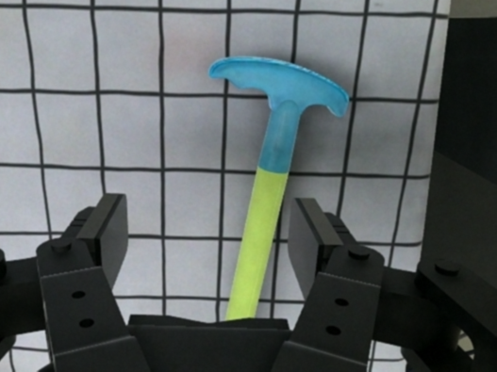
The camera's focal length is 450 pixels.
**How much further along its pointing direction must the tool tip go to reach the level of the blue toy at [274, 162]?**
About 0.10 meters

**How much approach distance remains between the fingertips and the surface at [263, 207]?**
About 0.10 meters

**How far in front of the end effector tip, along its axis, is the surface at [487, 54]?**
About 0.29 meters

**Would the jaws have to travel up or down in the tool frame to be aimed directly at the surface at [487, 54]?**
Up

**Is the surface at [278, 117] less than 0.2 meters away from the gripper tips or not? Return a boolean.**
True

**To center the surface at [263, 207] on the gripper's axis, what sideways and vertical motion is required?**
0.03 meters to the right / 0.03 meters down

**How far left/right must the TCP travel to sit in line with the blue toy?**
0.04 meters to the right

